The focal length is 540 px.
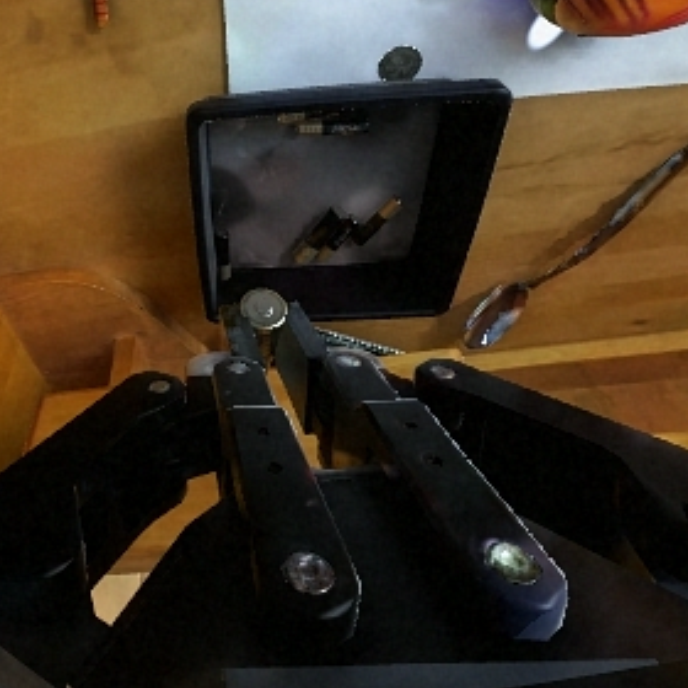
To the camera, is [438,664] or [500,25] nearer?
[438,664]

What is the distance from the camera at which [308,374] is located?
0.14 meters

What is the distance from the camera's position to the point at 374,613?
79 millimetres

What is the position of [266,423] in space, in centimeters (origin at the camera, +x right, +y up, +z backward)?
(-1.6, -1.2, -9.9)

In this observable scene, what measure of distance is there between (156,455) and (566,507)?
0.08 m

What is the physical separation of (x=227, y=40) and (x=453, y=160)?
6.17 inches

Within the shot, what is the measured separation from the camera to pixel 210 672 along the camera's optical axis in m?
0.07

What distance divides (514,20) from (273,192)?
0.17 m

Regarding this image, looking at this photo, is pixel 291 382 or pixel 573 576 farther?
pixel 291 382

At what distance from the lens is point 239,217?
0.38 meters

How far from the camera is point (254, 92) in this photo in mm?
307

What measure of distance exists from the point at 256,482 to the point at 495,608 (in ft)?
0.10

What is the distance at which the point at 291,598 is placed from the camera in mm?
70

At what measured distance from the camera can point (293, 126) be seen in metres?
0.33

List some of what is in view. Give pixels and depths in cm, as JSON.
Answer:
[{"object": "metal spoon", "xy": [477, 332], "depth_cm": 50.2}, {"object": "black open box", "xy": [232, 143], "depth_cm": 32.9}]

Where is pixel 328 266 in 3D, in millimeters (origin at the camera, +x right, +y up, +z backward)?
(-21, 65, -429)

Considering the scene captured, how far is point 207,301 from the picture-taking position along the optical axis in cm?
37.2
